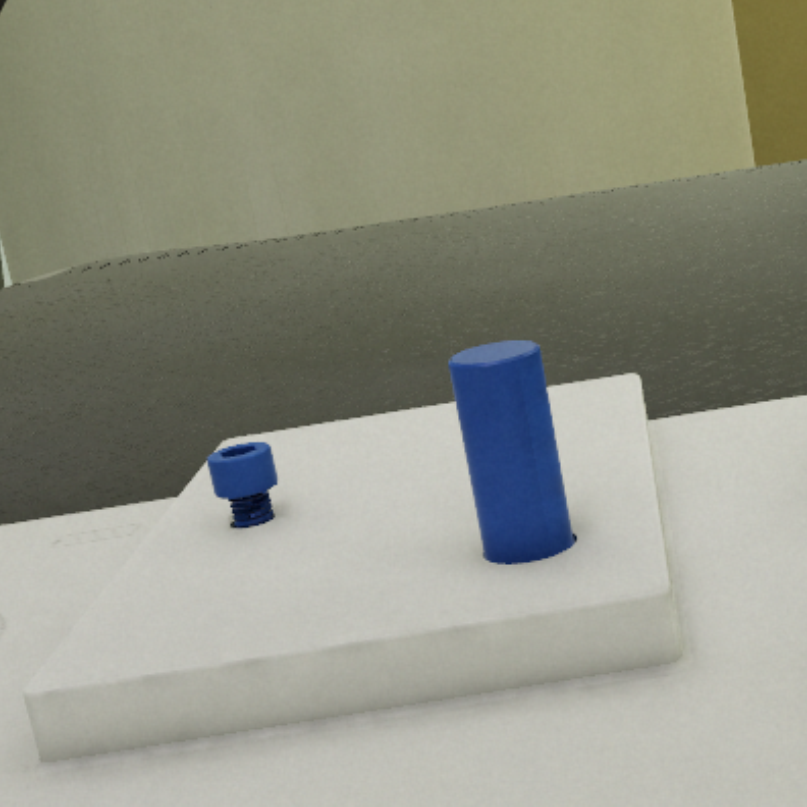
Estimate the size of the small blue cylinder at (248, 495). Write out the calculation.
Physical size ≈ 1.7 cm
Opposite edges: (236, 444), (256, 525)
Size in pixels = √((256 - 236)² + (525 - 444)²) = 83 px
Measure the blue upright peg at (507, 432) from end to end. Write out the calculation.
Physical size ≈ 3.9 cm
Opposite edges: (491, 342), (532, 562)
Size in pixels = √((532 - 491)² + (562 - 342)²) = 224 px
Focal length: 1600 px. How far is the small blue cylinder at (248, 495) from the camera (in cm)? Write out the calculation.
Depth = focal length × physical size / size in pixels = 1600 × 1.7 / 83 = 32.8 cm
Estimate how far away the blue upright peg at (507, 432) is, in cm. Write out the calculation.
Depth = focal length × physical size / size in pixels = 1600 × 3.9 / 224 = 27.9 cm
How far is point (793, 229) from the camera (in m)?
0.692
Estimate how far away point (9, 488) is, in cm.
47.2
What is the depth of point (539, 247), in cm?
76.1
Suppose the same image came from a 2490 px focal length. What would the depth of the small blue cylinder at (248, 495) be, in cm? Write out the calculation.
Depth = focal length × physical size / size in pixels = 2490 × 1.7 / 83 = 51.0 cm
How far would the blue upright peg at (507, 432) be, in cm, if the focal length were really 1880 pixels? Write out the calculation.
Depth = focal length × physical size / size in pixels = 1880 × 3.9 / 224 = 32.7 cm
